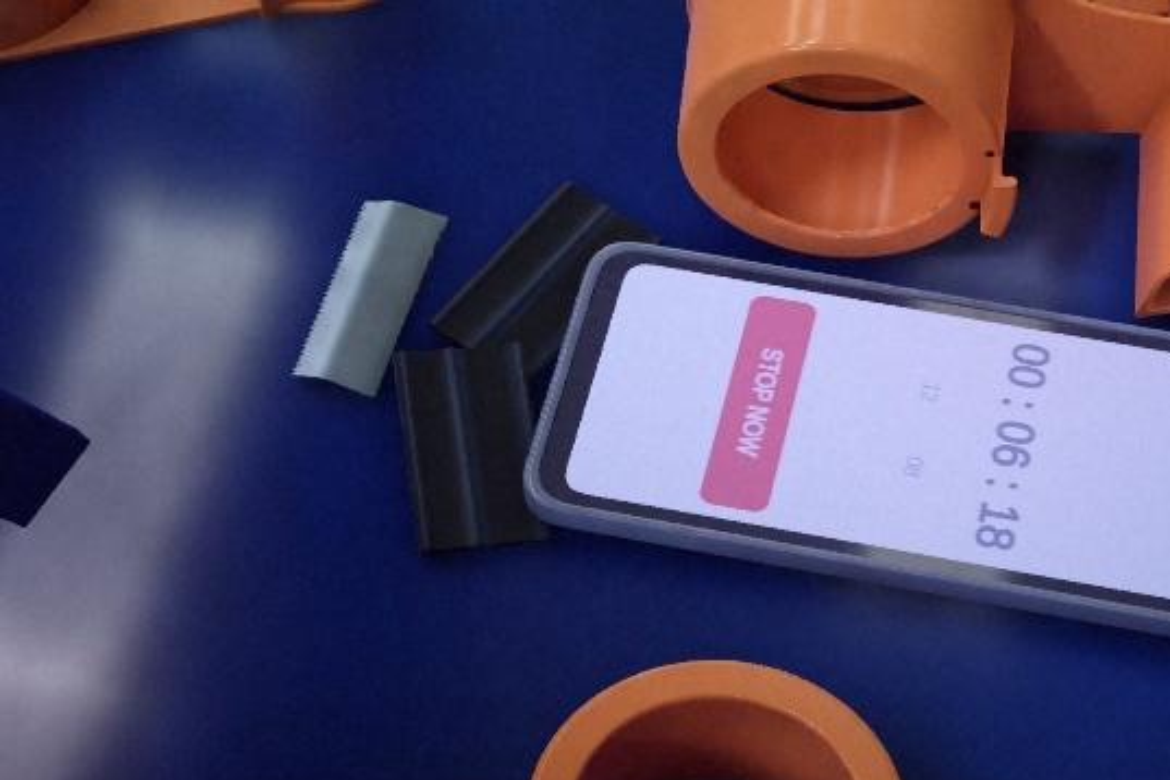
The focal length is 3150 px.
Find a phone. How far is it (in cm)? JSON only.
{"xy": [774, 460], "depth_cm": 71.1}
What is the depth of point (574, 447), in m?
0.713
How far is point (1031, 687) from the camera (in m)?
0.686
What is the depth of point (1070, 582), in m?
0.691
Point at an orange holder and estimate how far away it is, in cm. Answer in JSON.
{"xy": [789, 717], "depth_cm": 64.2}
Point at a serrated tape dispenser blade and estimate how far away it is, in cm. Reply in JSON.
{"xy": [347, 308], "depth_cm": 74.2}
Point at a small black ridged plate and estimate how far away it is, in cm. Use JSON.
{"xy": [478, 393], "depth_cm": 72.8}
